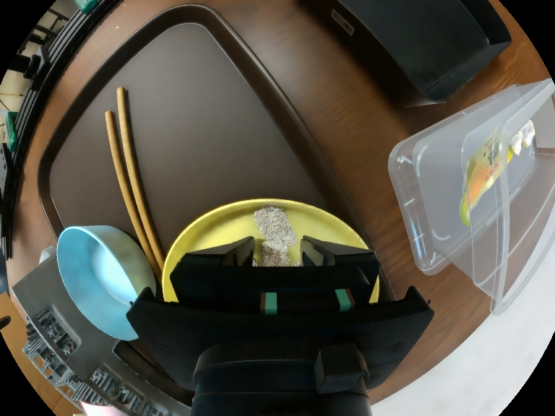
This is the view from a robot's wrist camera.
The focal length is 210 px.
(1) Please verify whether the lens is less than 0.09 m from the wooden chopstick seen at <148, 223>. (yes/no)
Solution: no
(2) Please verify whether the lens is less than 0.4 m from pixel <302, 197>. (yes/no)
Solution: yes
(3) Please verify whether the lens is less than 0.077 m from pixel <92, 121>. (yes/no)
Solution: no
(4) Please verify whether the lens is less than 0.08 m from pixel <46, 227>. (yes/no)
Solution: no
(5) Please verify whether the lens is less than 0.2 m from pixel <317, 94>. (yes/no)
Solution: yes
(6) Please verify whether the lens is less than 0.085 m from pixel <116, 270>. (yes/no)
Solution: no
